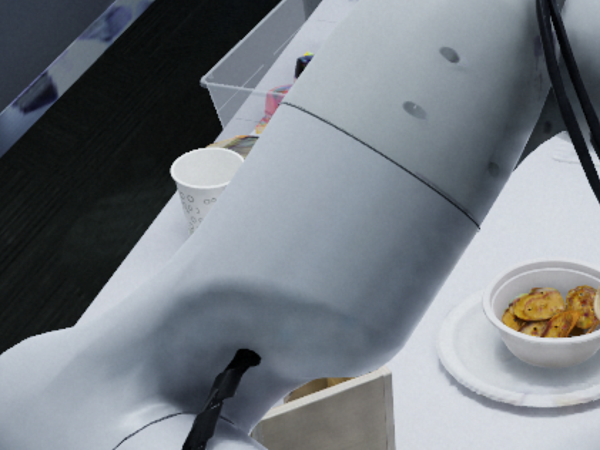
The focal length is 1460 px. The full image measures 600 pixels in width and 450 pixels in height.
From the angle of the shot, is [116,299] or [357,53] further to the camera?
[116,299]

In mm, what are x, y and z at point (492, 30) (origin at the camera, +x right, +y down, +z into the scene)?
(85, -86, 643)

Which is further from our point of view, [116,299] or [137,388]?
[116,299]

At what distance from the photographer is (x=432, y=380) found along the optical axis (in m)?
1.511

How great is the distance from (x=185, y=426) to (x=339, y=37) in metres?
0.188

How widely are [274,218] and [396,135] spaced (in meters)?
0.064

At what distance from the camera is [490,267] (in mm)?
1678

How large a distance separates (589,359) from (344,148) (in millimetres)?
943

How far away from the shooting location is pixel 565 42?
640 millimetres

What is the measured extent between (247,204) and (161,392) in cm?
9.6

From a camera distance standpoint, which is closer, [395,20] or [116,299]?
[395,20]

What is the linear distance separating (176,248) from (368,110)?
114.1cm

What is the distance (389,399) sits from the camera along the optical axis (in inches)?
51.82

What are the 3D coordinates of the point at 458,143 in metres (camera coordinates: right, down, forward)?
(0.069, -0.036, 0.639)

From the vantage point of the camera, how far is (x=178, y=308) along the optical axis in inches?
25.73

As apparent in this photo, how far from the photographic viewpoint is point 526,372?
150.8 centimetres

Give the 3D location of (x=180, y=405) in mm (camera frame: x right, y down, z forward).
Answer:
(-55, 82, 669)

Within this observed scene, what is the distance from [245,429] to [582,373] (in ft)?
2.785

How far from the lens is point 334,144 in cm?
63.8

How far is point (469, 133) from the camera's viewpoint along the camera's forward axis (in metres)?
0.640

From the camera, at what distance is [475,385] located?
1.476 meters
